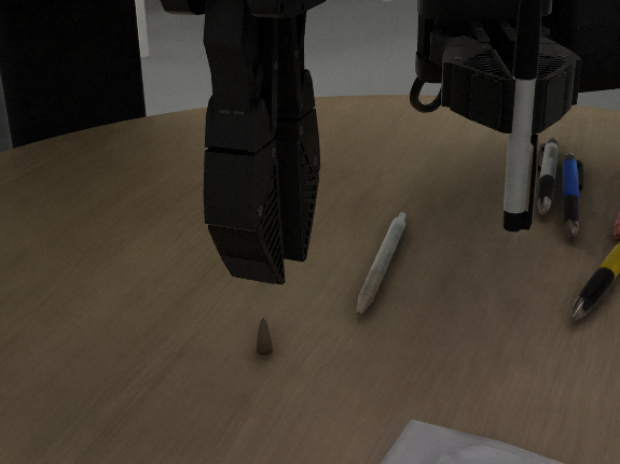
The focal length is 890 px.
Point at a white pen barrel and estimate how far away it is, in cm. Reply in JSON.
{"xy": [514, 142], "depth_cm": 43.8}
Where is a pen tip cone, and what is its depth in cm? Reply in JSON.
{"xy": [267, 349], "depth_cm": 47.5}
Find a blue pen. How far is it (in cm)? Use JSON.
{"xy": [574, 214], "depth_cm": 58.8}
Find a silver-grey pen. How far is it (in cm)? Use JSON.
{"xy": [547, 195], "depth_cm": 61.9}
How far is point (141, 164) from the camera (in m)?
0.75
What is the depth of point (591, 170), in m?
0.68
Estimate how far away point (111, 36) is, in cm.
92.2
